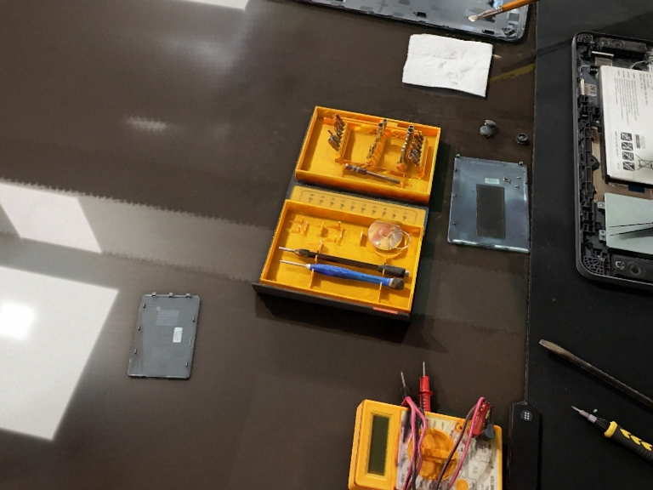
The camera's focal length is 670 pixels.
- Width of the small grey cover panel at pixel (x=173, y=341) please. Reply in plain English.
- It measures about 57 mm.
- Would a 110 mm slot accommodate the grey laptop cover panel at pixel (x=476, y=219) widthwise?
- Yes.
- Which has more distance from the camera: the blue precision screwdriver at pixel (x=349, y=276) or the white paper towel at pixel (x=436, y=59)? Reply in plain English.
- The white paper towel is deeper.
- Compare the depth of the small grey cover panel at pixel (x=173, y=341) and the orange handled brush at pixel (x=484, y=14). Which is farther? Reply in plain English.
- The orange handled brush is the more distant one.
